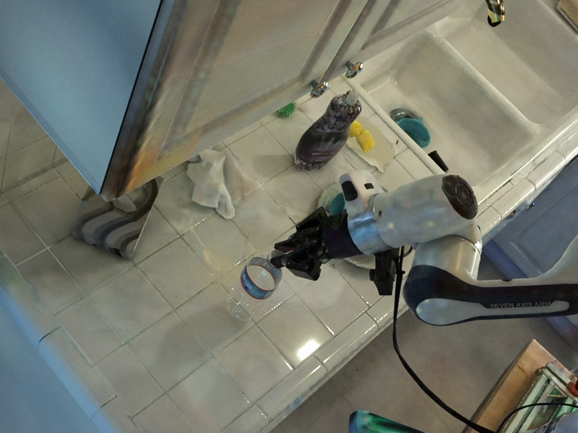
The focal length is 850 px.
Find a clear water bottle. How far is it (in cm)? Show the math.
Position in the image: (252, 298)
Edges: (239, 277), (271, 296)
Apparent size = sqrt((271 - 239)^2 + (296 - 277)^2) = 37 px
True size ≈ 6.6 cm
Depth = focal length * true size / apparent size = 850 * 6.6 / 37 = 151.6 cm
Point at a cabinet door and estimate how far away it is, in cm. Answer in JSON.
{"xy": [193, 101], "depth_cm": 98.3}
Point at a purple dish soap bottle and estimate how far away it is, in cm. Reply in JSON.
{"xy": [318, 142], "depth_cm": 174.4}
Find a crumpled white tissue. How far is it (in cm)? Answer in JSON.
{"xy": [212, 177], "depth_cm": 168.3}
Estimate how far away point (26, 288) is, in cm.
146.7
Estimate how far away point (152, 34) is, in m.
0.823
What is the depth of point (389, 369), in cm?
273.3
